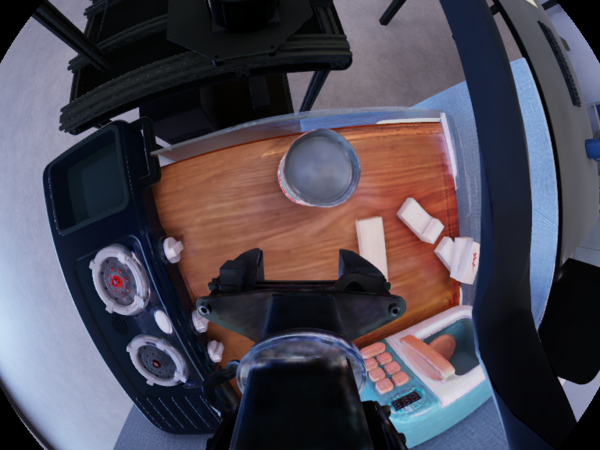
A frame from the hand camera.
> Along the viewing direction, how far away is the wooden block at pixel column 411, row 218? (Unit: centimetres) No need to be exact.
28 cm, roughly.
> Along the viewing direction, how far away is the rectangular block at pixel column 470, row 250? (Unit: centimetres) No need to be exact.
27 cm, roughly.
> Along the viewing direction, how far away is the dark toy stove at pixel column 150, row 321? (Unit: centimetres) No need to be exact.
22 cm, roughly.
> Along the viewing direction, how far away is the surface at column 463, row 274? (Unit: centimetres) No need to be exact.
27 cm, roughly.
